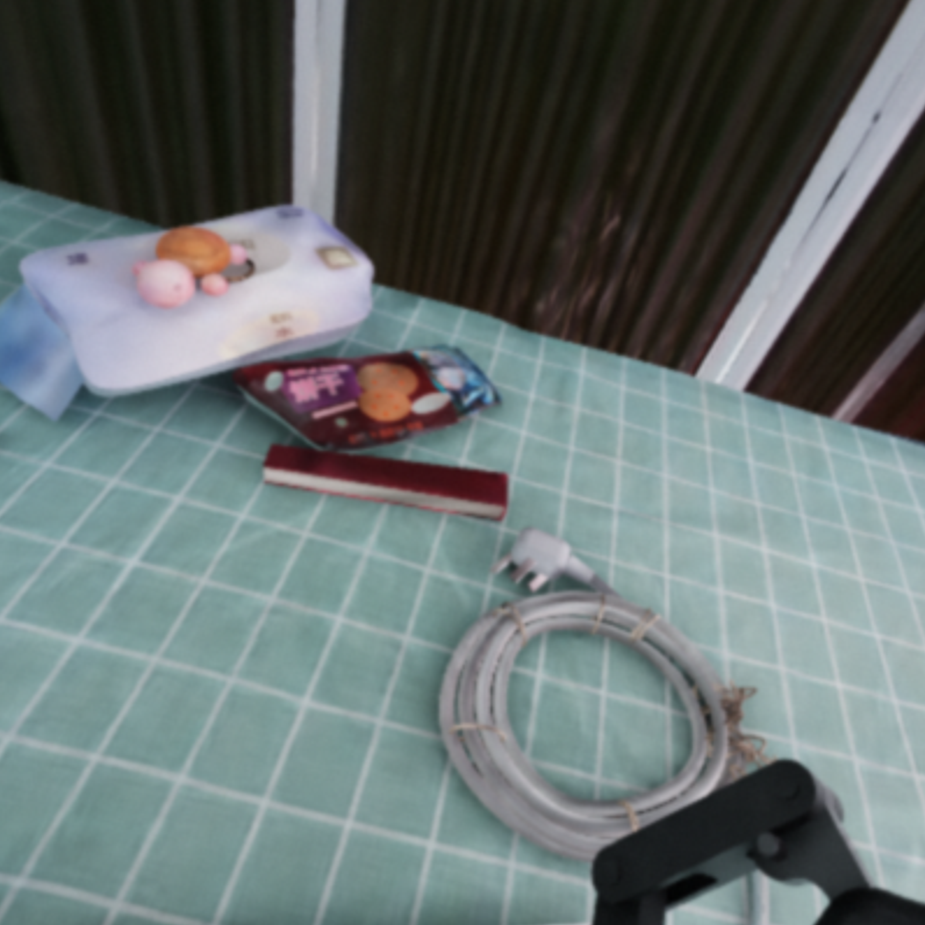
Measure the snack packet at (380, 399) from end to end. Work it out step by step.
Real size: about 17.2 cm
Opposite edges: (267, 411), (497, 388)
Size in pixels = sqrt((497 - 267)^2 + (411 - 388)^2) = 231 px
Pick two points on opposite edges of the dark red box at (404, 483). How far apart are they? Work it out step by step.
Real size: about 15.7 cm
Opposite edges: (262, 466), (508, 497)
Size in pixels = sqrt((508 - 262)^2 + (497 - 466)^2) = 248 px
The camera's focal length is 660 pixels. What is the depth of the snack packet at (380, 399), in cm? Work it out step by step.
Depth = focal length * real size / size in pixels = 660 * 17.2 / 231 = 49.1 cm
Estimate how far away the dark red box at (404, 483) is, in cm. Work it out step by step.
Depth = focal length * real size / size in pixels = 660 * 15.7 / 248 = 41.8 cm
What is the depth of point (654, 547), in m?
0.47
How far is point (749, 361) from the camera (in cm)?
90.6
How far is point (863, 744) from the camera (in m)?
0.40
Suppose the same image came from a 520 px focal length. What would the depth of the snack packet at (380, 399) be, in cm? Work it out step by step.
Depth = focal length * real size / size in pixels = 520 * 17.2 / 231 = 38.7 cm
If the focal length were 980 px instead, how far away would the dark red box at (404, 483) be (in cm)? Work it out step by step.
Depth = focal length * real size / size in pixels = 980 * 15.7 / 248 = 62.0 cm
